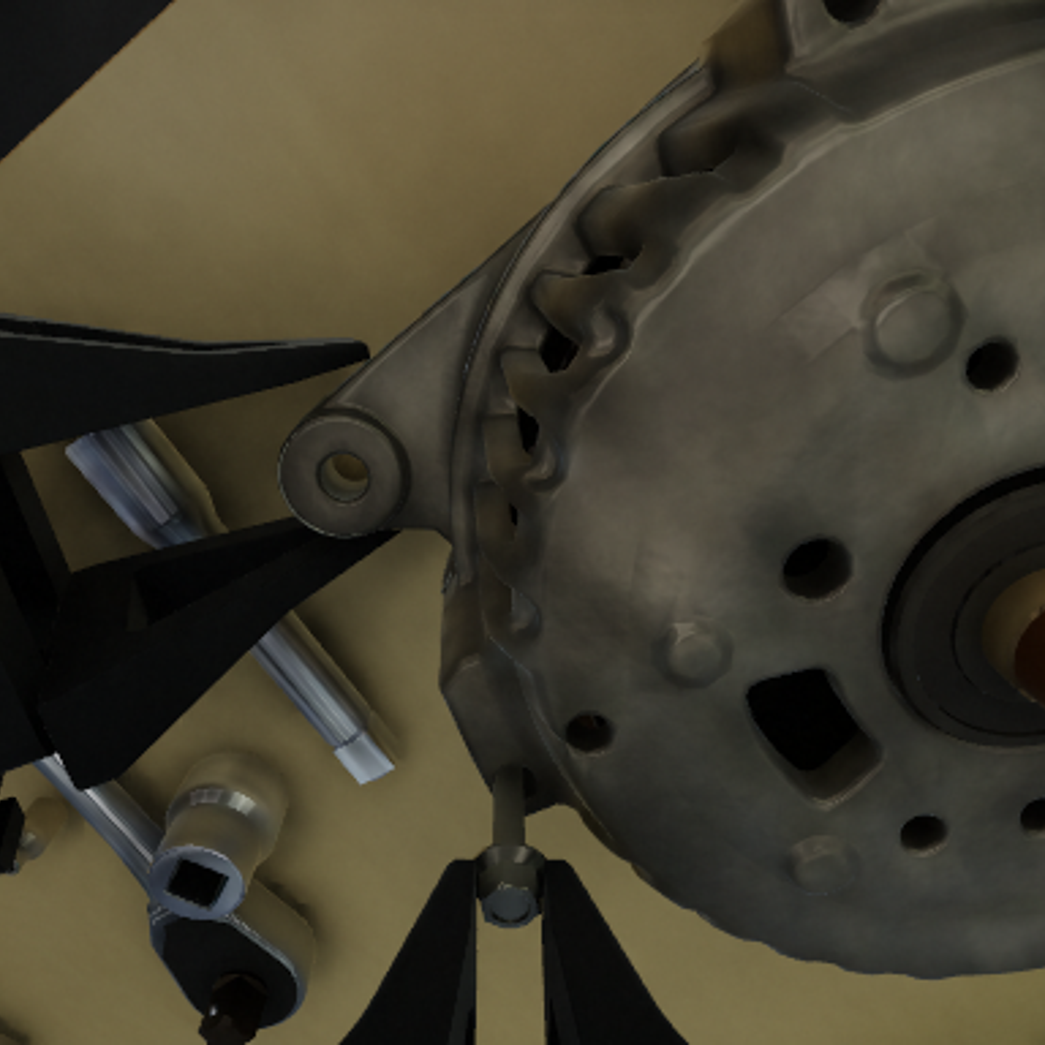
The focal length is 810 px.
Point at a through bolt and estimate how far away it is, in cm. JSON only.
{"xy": [499, 874], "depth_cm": 9.6}
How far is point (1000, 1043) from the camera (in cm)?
29.2
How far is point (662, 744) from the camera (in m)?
0.096
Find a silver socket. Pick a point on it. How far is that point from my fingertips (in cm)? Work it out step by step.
Where the fingertips would meet: pixel (509, 898), depth ≈ 10.3 cm
Silver socket: pixel (197, 853), depth ≈ 21.7 cm
Ahead = object depth - fingertip depth = 21.7 - 10.3 = 11.4 cm
Right of the fingertips ≈ -8.1 cm
Down from the fingertips ≈ 4.1 cm
Straight-line distance = √(ahead² + right² + down²) = √(11.4² + (-8.1)² + 4.1²) = 14.6 cm
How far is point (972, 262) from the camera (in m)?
0.075
